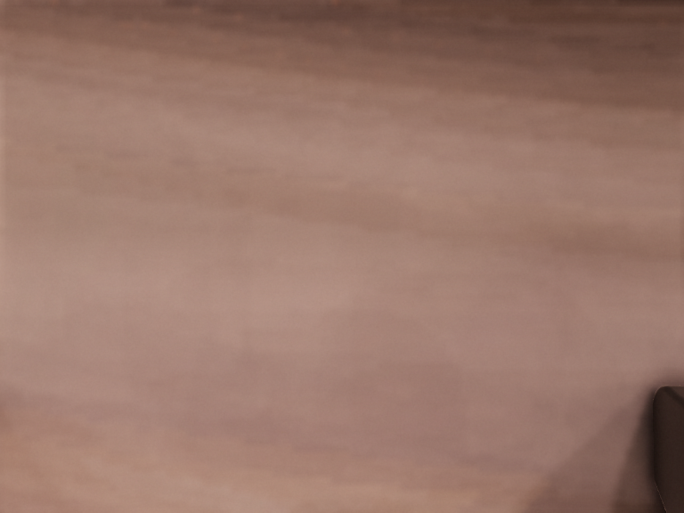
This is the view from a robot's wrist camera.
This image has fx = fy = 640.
Query: How far does the camera sit from the surface at (115, 347)? No need to be exact.
Result: approximately 8 centimetres
Query: Depth to the surface at (504, 462), please. No need to be exact.
Result: approximately 8 centimetres
Query: Find the distance between the surface at (624, 353) and the camera. No need to be exact.
Result: approximately 8 centimetres
Query: Let me check the distance from the surface at (163, 451) to the surface at (233, 82). No need to be exact.
Result: approximately 5 centimetres
Query: Give an estimate of the distance between the surface at (504, 462) and the surface at (391, 77). No need to be exact.
Result: approximately 5 centimetres
